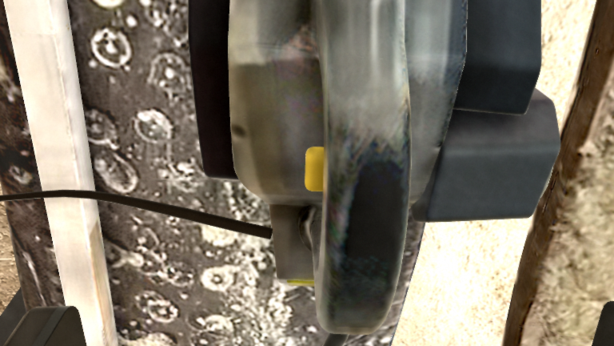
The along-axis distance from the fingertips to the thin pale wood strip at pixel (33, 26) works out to 0.208m.
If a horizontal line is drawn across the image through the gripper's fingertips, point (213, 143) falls above it.
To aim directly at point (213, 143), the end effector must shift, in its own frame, down.
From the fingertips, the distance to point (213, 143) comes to 0.187m.
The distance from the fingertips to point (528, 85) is 0.169m.
